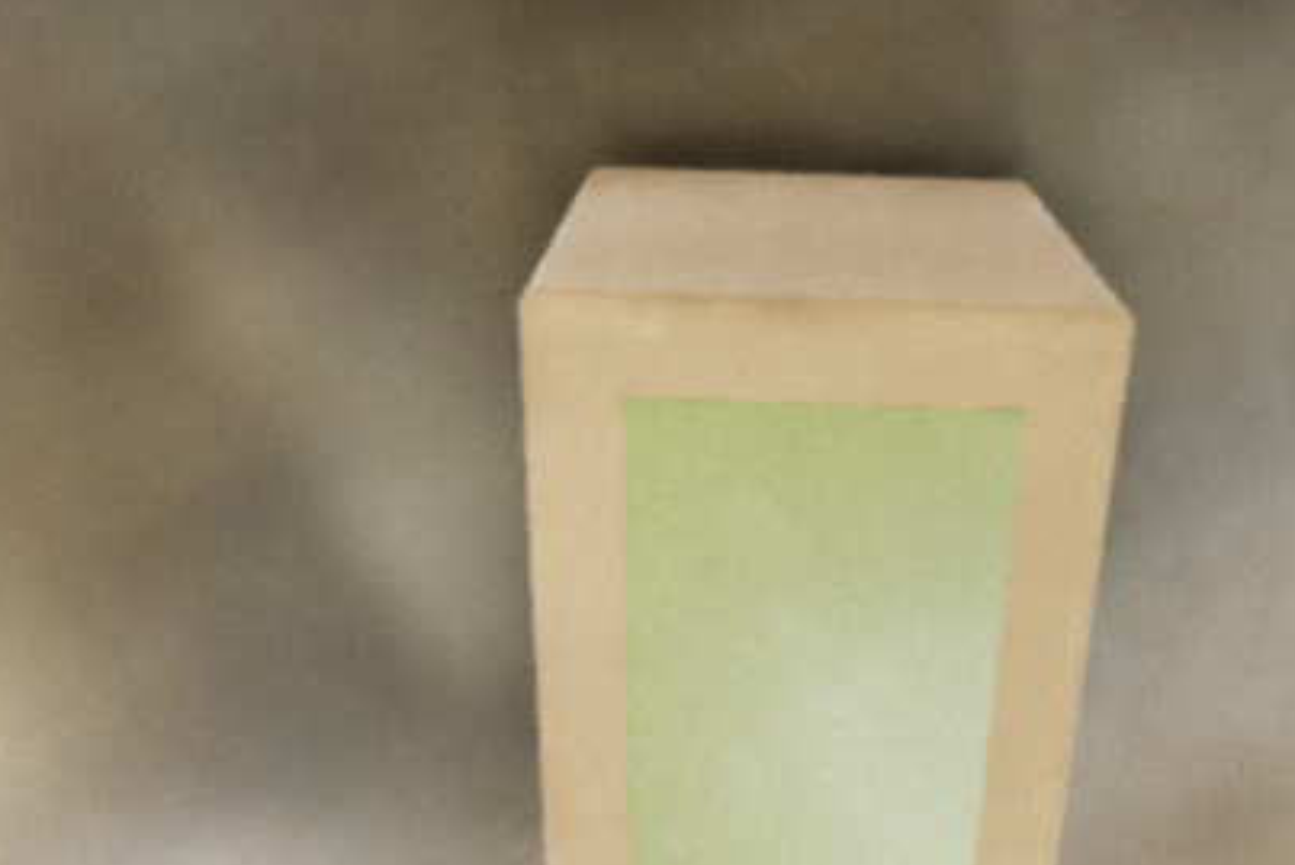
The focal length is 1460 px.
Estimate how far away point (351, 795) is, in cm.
24.5
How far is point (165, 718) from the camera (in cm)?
23.8
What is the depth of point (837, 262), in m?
0.15
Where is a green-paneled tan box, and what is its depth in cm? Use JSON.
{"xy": [766, 808], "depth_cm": 16.6}
